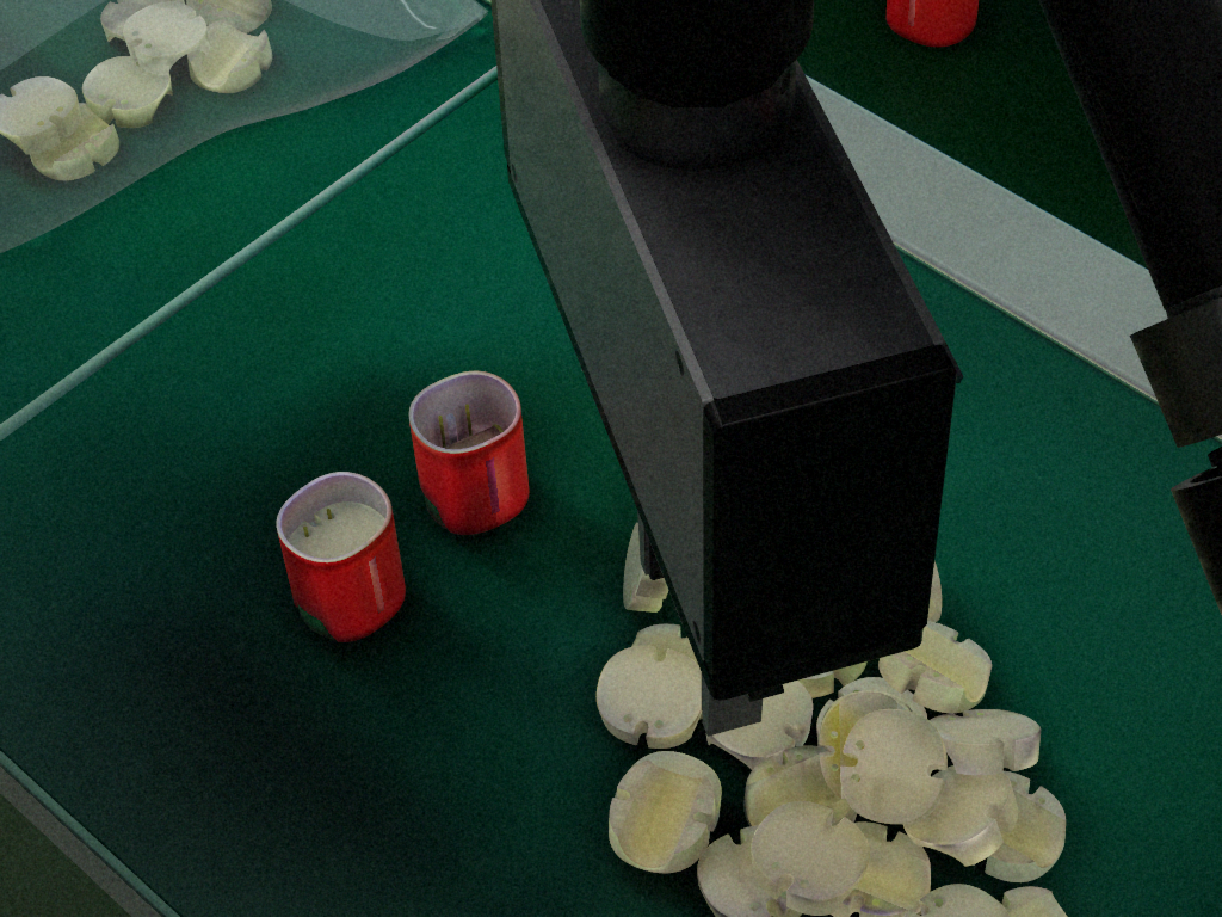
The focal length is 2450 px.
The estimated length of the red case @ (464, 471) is forty-five millimetres.
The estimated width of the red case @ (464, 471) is thirty millimetres.
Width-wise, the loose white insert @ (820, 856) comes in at twenty-eight millimetres.
